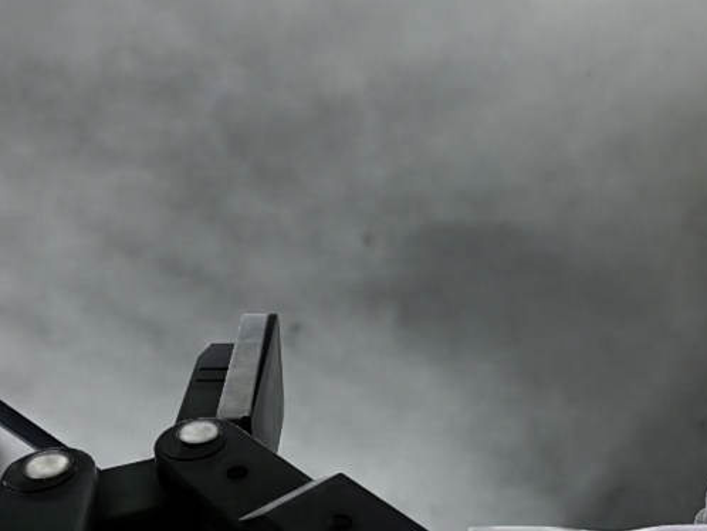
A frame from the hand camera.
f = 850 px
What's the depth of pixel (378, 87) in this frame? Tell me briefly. That's 25.9 cm.
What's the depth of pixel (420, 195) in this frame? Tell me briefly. That's 27.2 cm.
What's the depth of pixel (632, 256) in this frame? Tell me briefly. That's 28.3 cm.
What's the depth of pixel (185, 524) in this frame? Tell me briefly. That's 11.1 cm.
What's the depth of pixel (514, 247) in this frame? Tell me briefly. That's 28.0 cm.
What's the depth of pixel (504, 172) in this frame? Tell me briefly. That's 27.0 cm.
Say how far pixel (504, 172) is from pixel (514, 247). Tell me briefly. Roughly 2.6 cm in a straight line.
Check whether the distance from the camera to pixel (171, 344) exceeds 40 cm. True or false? false
